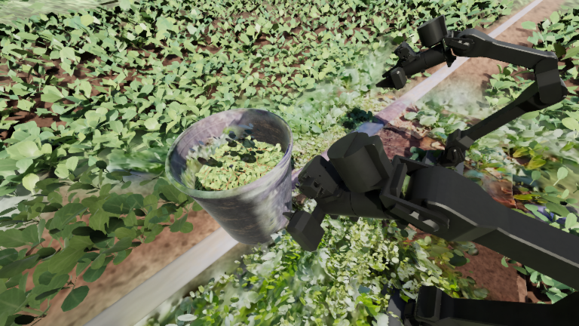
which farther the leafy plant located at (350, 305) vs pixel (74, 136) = pixel (74, 136)
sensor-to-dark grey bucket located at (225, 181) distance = 55.0 cm
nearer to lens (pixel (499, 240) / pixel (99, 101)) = pixel (499, 240)
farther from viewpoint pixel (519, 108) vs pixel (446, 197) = pixel (519, 108)
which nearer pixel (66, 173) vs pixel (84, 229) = pixel (84, 229)
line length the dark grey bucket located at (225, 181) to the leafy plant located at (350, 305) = 46.6 cm
